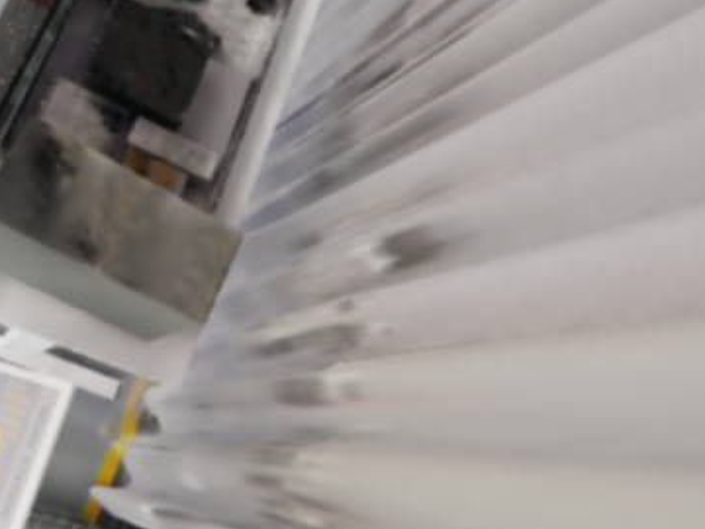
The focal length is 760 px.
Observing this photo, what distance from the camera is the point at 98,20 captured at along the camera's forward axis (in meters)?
1.703

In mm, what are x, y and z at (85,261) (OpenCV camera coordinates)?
(-456, -7, 1257)

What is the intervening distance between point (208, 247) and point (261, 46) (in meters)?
0.754

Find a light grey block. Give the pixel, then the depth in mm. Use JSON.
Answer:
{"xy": [190, 159], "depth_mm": 1709}

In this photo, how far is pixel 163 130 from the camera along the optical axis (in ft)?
5.534

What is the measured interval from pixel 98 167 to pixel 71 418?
1287 mm

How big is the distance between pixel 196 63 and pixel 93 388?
1148 mm

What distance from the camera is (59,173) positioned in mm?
1259

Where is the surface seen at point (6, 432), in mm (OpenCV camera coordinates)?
(-593, 280, 1276)

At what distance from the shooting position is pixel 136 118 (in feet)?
5.597

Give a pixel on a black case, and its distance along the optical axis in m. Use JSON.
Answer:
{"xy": [141, 81], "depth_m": 1.645}

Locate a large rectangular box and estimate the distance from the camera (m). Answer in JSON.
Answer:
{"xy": [140, 259], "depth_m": 1.306}

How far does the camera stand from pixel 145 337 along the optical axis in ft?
5.275

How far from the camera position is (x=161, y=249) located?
1.329 m

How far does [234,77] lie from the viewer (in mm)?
1859

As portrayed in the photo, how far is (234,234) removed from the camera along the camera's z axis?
140.6cm
